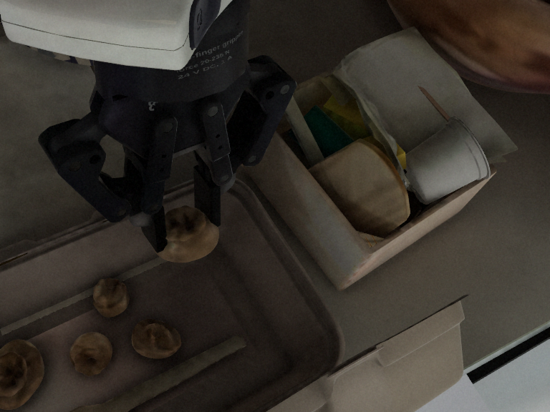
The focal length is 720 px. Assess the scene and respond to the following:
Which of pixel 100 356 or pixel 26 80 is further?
pixel 26 80

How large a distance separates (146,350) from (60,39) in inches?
9.46

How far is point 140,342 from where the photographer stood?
0.433 m

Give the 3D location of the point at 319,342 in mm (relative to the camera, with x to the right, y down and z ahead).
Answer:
(28, 85, 446)

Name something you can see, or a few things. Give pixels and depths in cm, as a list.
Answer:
- small white container [455,142]: 47.4 cm
- cream utensil [145,390]: 42.6 cm
- off-white stick [295,119]: 49.0 cm
- dumpling [158,332]: 44.1 cm
- tissue [377,79]: 52.2 cm

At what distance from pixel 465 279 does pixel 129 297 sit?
0.245 meters

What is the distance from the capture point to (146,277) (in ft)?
1.549

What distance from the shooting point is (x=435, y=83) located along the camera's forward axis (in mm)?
533

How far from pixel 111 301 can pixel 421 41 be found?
11.75 inches

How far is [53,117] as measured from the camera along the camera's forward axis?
1.689ft

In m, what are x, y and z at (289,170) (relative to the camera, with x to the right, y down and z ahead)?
(0.010, -0.024, 0.481)

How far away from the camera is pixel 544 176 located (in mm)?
599

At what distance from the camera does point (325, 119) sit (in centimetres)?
50.1

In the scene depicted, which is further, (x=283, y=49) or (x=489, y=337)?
(x=283, y=49)

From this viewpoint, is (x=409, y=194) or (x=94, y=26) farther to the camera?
(x=409, y=194)

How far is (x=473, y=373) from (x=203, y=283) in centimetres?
53.2

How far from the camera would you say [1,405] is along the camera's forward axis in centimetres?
40.5

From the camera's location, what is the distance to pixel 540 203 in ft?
1.915
